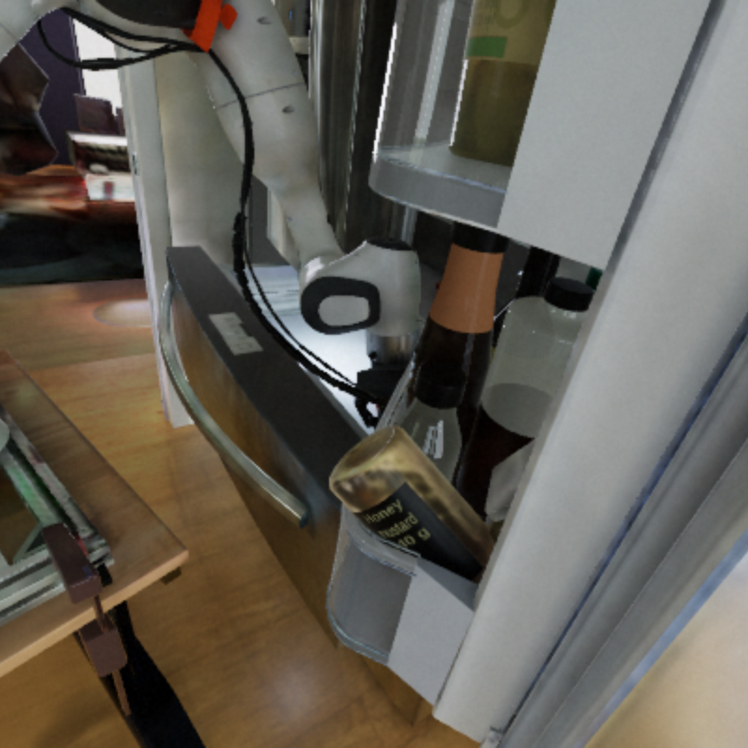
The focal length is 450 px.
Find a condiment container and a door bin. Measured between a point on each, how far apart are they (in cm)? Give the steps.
Condiment container: at (374, 479), depth ≈ 23.6 cm
Door bin: at (378, 601), depth ≈ 26.5 cm
Difference across the image ≈ 7.8 cm
Depth difference = 26.5 - 23.6 = 2.9 cm
Total distance = √(difference across the image² + depth difference²) = √(7.8² + 2.9²) = 8.3 cm
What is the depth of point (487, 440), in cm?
35.7
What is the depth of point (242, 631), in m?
1.165
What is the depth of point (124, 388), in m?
1.923
